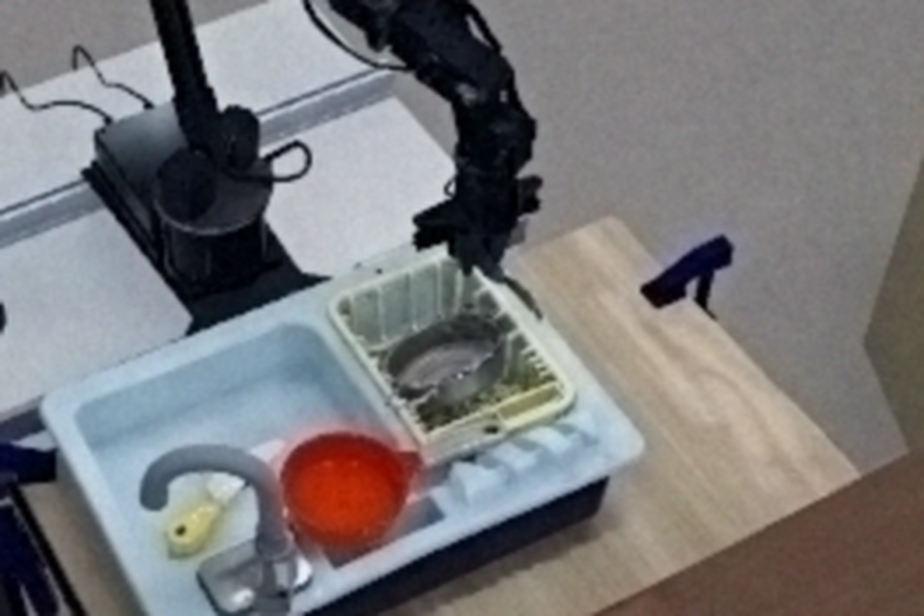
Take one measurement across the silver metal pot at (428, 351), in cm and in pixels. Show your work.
True size ≈ 9.9 cm
Opposite edges: (382, 374), (503, 344)
Size in the image = sqrt((503 - 382)^2 + (374 - 344)^2) = 125 px
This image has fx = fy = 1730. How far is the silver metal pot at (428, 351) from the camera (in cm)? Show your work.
Depth = focal length * true size / size in the image = 1730 * 9.9 / 125 = 137.0 cm
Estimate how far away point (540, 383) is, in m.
1.333
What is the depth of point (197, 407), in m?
1.387
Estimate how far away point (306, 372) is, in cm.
140.4
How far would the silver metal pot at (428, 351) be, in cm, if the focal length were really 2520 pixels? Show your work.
Depth = focal length * true size / size in the image = 2520 * 9.9 / 125 = 199.6 cm
